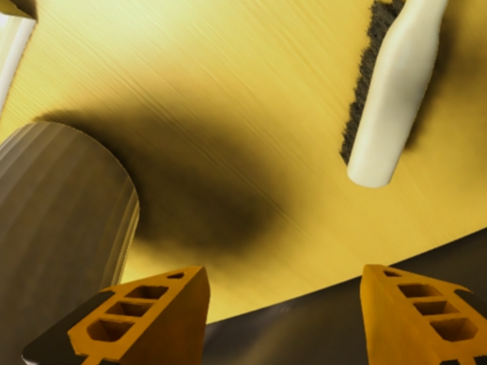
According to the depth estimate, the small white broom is seven inches from the camera.
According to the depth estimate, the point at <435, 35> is six inches from the camera.
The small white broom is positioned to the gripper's right.
